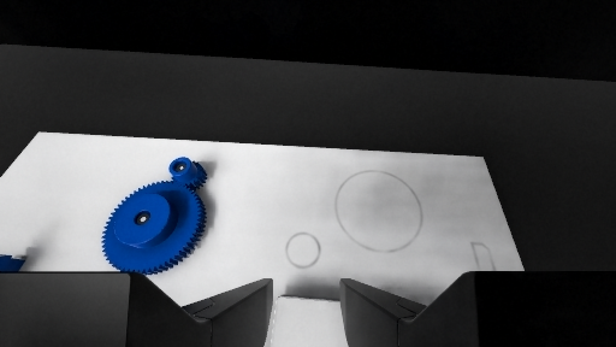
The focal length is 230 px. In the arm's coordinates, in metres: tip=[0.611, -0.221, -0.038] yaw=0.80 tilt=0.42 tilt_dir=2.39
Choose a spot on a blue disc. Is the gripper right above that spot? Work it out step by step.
Blue disc: at (173, 234)
Where the gripper would land: (307, 295)
Offset right in the picture ≈ -0.086 m
Offset up in the picture ≈ 0.034 m
Picture right, in the arm's axes = (cos(yaw), sin(yaw)) = (cos(0.80), sin(0.80)) = (0.697, 0.717)
Picture up, in the arm's axes = (-sin(yaw), cos(yaw)) = (-0.717, 0.697)
Move = offset right × picture right + offset up × picture up = -0.086 × (0.697, 0.717) + 0.034 × (-0.717, 0.697) = (-0.084, -0.038) m
Target = tip + move = (0.611, -0.221) + (-0.084, -0.038) = (0.527, -0.259) m
Length of the move = √((-0.084)² + (-0.038)²) = 0.092 m
Lined up (within 0.02 m)? 0.092 ≥ 0.02, so no
